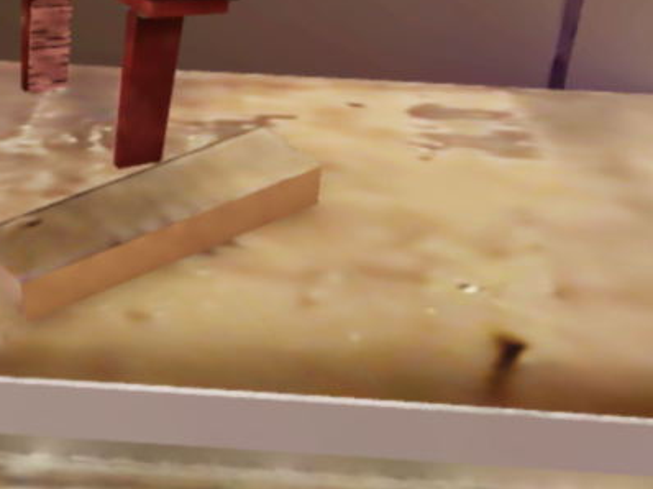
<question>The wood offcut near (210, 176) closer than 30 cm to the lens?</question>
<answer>No.</answer>
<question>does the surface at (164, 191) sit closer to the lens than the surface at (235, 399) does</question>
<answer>No.</answer>
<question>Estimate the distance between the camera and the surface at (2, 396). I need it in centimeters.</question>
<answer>Around 37 cm.</answer>
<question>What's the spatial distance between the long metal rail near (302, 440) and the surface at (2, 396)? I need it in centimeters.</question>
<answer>Around 12 cm.</answer>
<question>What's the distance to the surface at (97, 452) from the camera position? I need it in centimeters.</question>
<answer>Around 38 cm.</answer>
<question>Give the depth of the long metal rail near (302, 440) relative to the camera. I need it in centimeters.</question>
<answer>Around 38 cm.</answer>
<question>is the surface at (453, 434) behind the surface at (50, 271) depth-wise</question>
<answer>No.</answer>
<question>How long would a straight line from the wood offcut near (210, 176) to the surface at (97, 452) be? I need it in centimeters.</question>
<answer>Around 18 cm.</answer>
